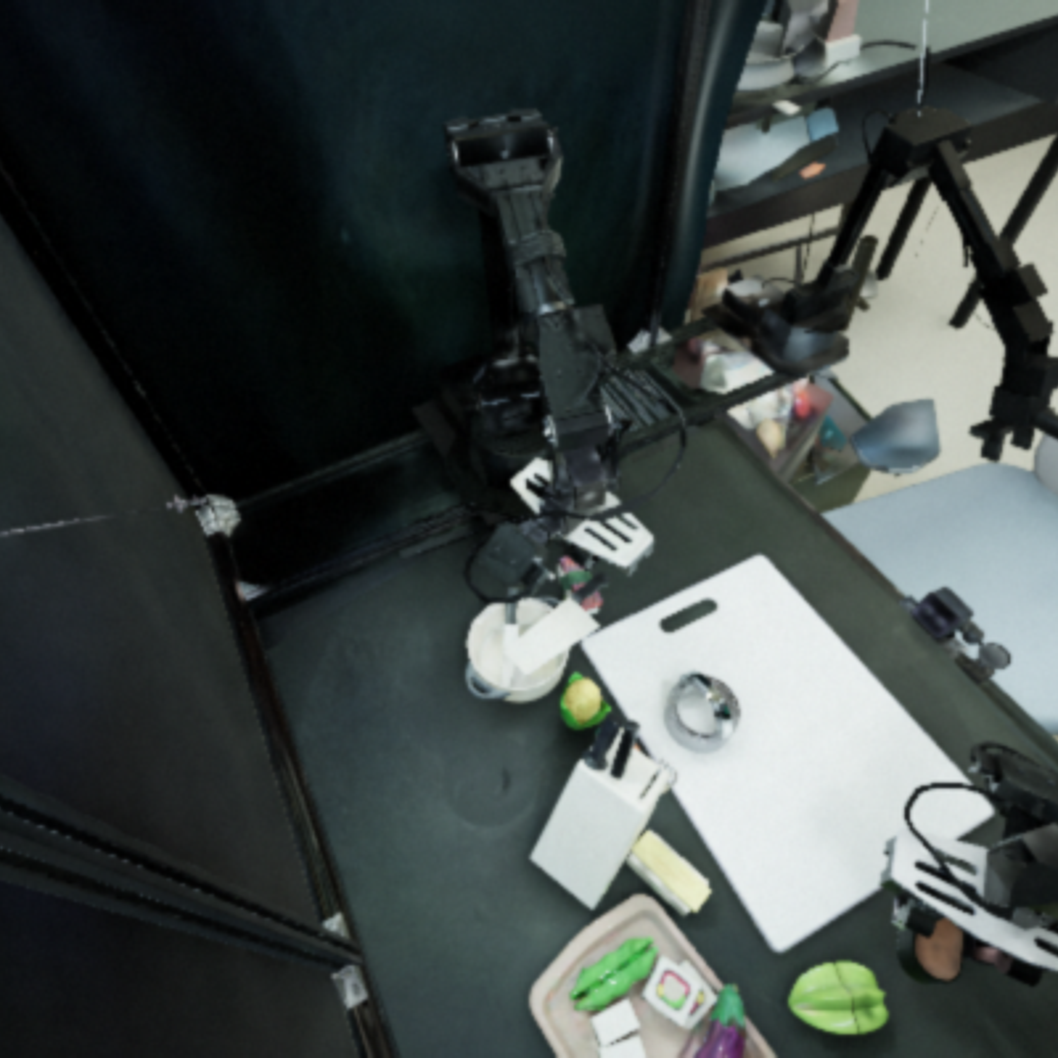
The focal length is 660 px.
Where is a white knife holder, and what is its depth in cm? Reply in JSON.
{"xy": [593, 815], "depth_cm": 59.7}
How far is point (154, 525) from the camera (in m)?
0.665
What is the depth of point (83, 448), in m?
0.544
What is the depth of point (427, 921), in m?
0.646
